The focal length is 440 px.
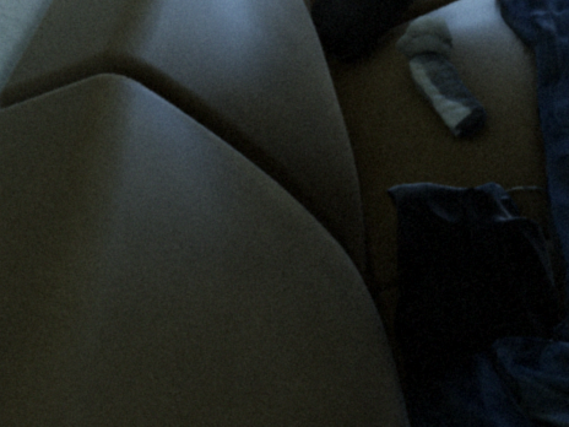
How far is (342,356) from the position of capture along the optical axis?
0.32 meters

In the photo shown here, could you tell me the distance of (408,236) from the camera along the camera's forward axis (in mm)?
460

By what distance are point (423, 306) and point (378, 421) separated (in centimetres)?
15.1

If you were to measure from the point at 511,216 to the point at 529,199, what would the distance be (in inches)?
2.95

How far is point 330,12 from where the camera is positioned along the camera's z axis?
889mm

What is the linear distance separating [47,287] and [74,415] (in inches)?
2.35

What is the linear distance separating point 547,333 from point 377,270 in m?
0.25

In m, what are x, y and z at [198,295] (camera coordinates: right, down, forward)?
(-0.048, 0.045, 0.248)

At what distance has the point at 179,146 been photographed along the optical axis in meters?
0.31

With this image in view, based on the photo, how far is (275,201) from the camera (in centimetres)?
36.9

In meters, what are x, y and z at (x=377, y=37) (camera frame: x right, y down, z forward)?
(0.192, -0.365, 0.878)

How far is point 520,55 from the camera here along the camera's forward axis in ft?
2.23

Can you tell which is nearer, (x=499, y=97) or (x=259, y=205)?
(x=259, y=205)

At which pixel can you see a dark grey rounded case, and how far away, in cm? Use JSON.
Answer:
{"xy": [355, 14], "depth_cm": 84.2}

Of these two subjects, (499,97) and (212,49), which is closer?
(212,49)

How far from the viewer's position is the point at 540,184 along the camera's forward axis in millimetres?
575

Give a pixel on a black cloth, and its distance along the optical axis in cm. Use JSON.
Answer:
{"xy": [499, 270], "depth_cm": 42.9}

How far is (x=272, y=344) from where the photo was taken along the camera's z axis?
26.9cm

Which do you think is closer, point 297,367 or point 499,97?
point 297,367
